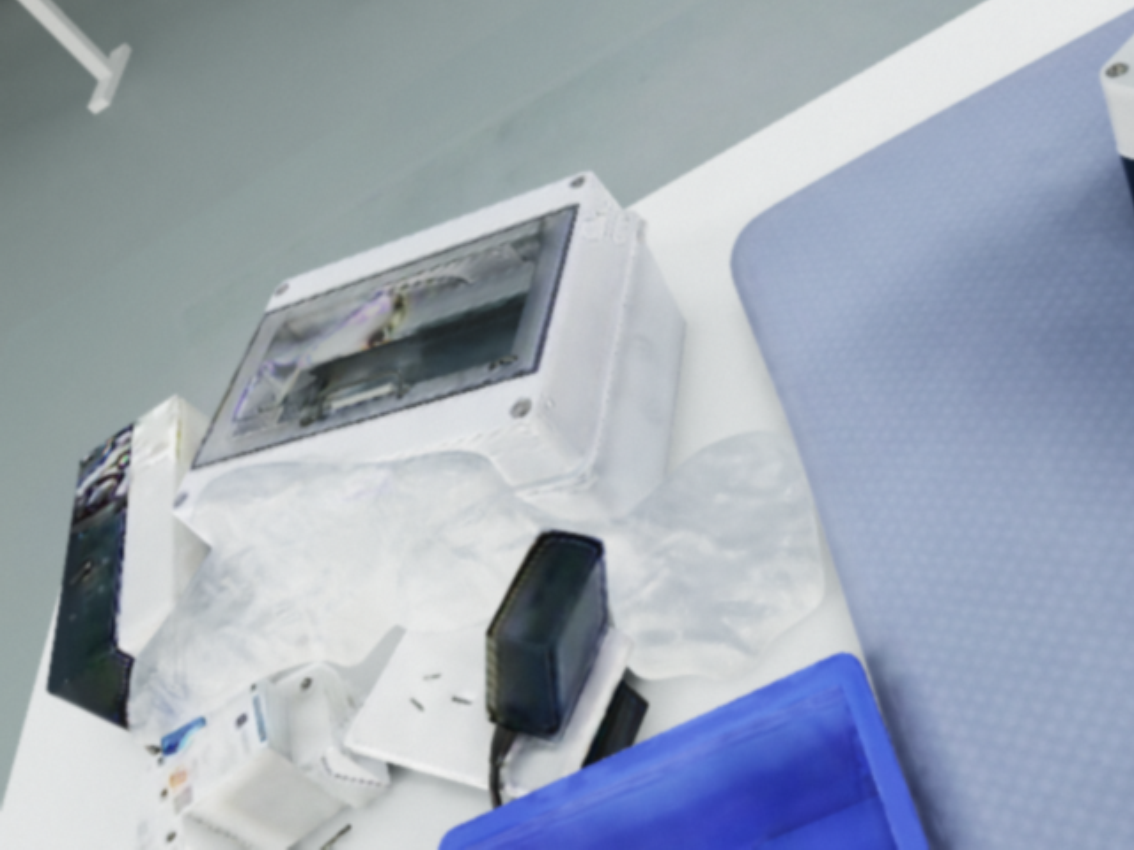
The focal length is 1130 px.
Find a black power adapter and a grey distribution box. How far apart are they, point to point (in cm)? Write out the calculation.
Black power adapter: pixel (534, 622), depth ~ 38.3 cm
Grey distribution box: pixel (539, 351), depth ~ 42.5 cm
Difference across the image ~ 9.2 cm
Depth difference = 42.5 - 38.3 = 4.2 cm
Total distance = sqrt(difference across the image**2 + depth difference**2) = sqrt(9.2**2 + 4.2**2) = 10.1 cm
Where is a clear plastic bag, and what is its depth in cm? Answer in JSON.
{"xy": [714, 581], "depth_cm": 41.4}
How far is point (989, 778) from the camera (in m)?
0.30
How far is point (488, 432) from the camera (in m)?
0.41
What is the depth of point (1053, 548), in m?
0.34
